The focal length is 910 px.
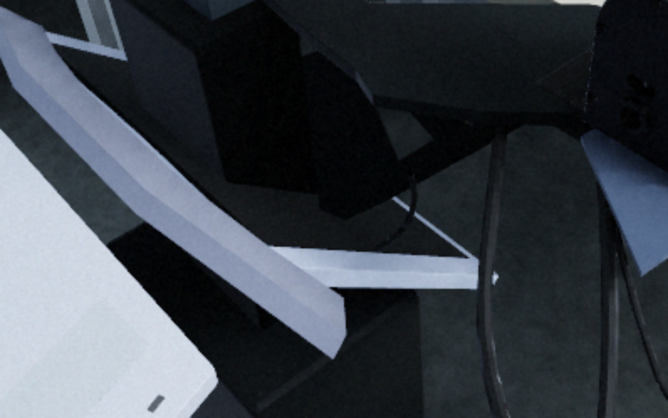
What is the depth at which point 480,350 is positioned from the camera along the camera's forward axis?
0.401 meters

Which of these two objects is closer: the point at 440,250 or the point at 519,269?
the point at 440,250

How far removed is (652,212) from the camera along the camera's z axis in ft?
1.313

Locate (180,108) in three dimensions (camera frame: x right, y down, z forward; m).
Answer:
(-0.103, -0.068, 0.614)

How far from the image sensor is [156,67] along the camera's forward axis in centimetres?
61.1

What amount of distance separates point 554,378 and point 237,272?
33.03 inches

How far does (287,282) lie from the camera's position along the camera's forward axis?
50.7 cm

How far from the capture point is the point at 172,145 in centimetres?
63.4

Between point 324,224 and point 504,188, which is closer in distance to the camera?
point 324,224

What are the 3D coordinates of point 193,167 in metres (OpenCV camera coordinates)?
(-0.094, -0.028, 0.613)

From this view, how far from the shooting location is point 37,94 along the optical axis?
62.2cm

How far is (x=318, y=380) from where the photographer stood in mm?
704

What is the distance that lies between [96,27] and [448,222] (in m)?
0.628

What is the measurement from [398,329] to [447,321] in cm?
60.0

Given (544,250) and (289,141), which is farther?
(544,250)

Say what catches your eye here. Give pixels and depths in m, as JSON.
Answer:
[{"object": "black cable", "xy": [490, 376], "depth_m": 0.391}]

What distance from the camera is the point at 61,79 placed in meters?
0.652

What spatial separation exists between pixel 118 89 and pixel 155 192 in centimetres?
18.4
